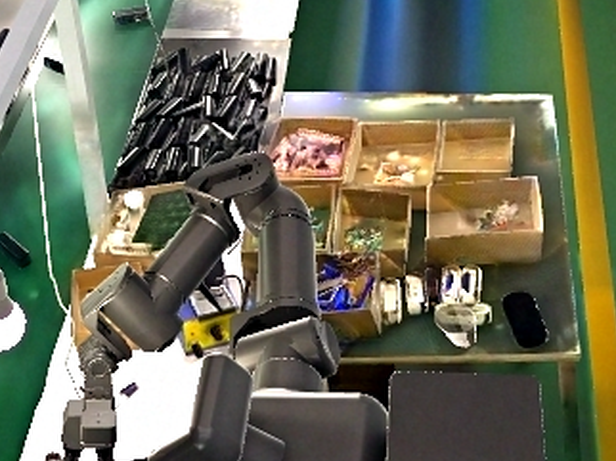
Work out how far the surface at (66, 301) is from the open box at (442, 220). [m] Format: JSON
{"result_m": 0.77}
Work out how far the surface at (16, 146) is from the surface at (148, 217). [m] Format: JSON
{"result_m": 0.51}
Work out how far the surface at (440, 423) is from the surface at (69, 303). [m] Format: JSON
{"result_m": 1.26}
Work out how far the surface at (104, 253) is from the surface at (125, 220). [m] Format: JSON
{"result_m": 0.15}
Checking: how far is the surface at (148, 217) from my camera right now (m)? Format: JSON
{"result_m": 2.79}
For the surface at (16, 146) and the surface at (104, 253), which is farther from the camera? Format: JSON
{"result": "surface at (16, 146)"}
